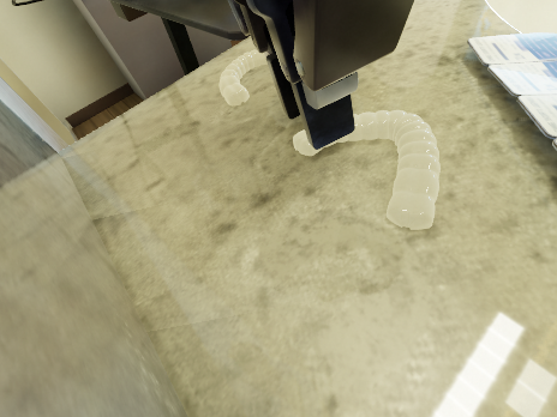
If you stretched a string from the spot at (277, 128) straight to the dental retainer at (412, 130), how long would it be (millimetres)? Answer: Around 68 mm.
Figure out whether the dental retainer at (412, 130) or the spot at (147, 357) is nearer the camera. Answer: The spot at (147, 357).
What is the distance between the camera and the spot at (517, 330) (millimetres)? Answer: Around 93 mm.
